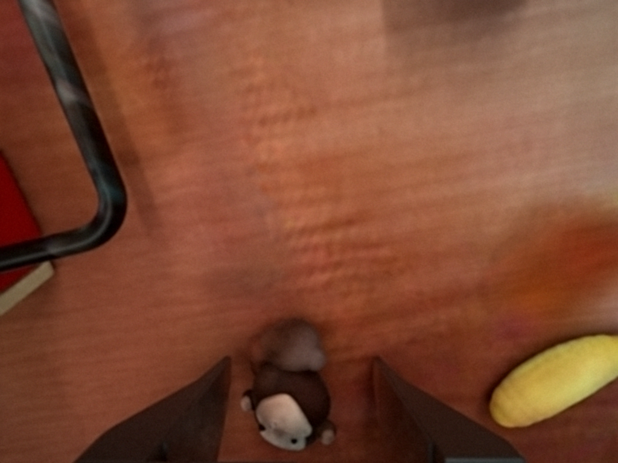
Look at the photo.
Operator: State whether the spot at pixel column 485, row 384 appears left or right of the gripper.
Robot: Right.
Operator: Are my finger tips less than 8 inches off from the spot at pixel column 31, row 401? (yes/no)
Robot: Yes.
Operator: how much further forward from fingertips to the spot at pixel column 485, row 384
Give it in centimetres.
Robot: 0.9 centimetres.
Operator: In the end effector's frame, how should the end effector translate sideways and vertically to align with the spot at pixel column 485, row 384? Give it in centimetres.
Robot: Right: 8.6 centimetres / down: 1.1 centimetres.
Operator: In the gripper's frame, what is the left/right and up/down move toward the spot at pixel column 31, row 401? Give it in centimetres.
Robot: Left: 13.4 centimetres / down: 2.2 centimetres.
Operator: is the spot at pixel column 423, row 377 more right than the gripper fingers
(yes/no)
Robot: Yes.
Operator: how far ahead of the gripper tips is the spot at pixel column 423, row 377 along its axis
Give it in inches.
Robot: 0.3 inches.
